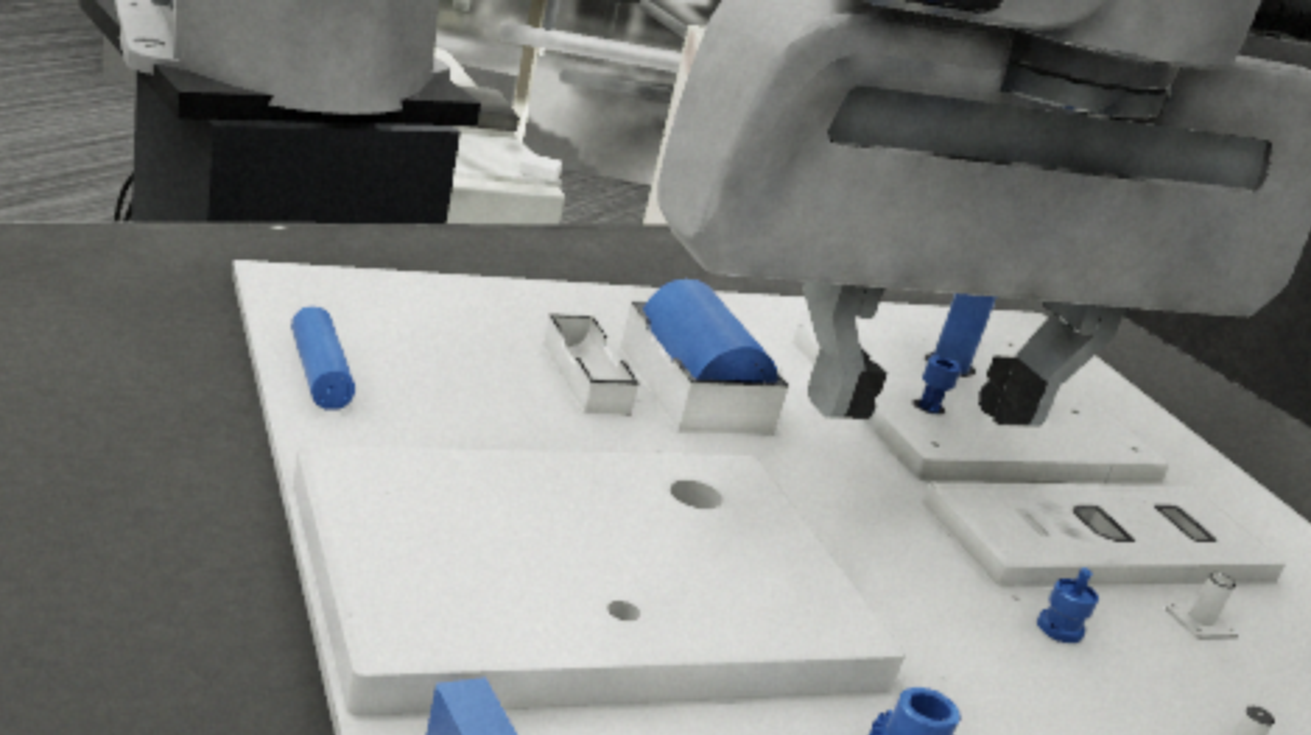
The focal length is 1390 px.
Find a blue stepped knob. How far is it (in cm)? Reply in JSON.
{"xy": [1074, 610], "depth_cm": 41.6}
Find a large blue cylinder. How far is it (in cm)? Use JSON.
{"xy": [700, 339], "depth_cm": 49.4}
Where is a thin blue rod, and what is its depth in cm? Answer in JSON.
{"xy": [317, 359], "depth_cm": 45.7}
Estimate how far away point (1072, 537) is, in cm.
46.2
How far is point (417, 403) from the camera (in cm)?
47.3
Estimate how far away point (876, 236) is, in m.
0.376
